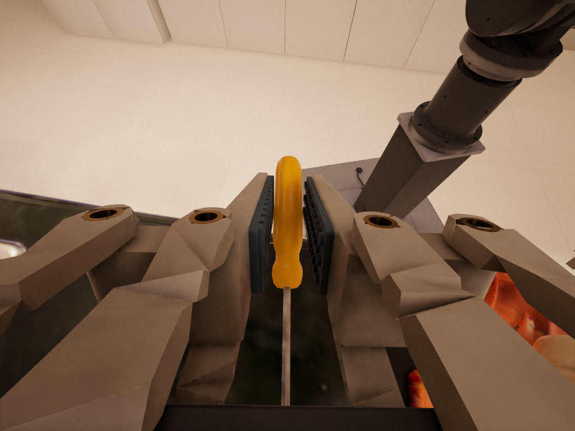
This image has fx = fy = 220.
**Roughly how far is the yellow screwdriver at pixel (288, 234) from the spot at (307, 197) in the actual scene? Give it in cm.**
Looks like 2.0 centimeters.

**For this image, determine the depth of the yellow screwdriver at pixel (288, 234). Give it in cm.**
9.5 centimeters, roughly.

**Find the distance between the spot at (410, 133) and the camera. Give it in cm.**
47.7 centimeters from the camera.

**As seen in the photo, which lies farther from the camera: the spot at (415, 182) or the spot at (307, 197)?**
I'd go with the spot at (415, 182).

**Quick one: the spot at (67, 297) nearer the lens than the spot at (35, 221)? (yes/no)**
yes

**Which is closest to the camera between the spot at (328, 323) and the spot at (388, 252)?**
Should be the spot at (388, 252).

